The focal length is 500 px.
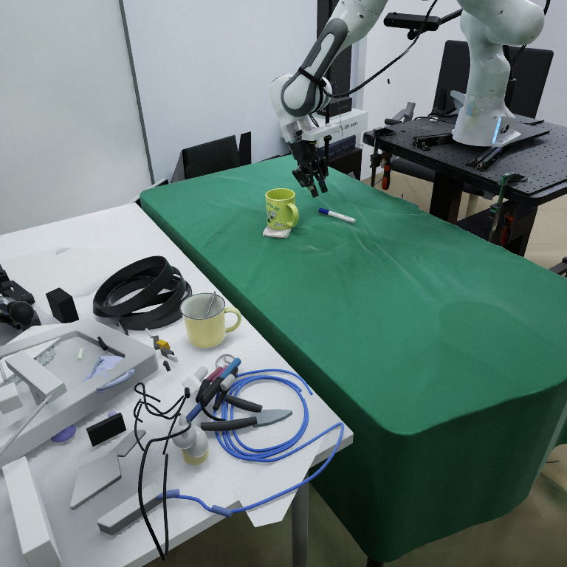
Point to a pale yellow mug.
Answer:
[197,303]

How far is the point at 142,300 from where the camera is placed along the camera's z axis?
1.11 metres

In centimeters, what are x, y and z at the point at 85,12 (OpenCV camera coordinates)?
(-81.0, -110.9, 205.0)

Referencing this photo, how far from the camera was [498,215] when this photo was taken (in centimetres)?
140.8

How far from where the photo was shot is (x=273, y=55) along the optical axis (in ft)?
9.15

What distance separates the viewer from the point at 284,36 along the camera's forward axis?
109.88 inches

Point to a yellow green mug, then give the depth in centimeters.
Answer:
(286,206), 142.4 centimeters

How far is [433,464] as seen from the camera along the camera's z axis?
93.0 cm

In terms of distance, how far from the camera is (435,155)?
157.0cm

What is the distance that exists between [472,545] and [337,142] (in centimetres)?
219.5

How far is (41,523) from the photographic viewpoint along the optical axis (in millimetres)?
694

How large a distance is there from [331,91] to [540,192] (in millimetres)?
635

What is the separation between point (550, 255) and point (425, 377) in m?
2.20

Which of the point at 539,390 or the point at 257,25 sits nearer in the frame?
the point at 539,390

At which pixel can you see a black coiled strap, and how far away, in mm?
(167,320), 1148 mm

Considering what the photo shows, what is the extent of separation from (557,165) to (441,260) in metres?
0.52

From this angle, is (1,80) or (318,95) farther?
(1,80)

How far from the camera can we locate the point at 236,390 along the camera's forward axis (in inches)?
37.95

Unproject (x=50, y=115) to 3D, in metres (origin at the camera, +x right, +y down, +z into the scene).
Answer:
(-0.981, -0.707, 2.112)

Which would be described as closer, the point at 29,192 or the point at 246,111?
the point at 29,192
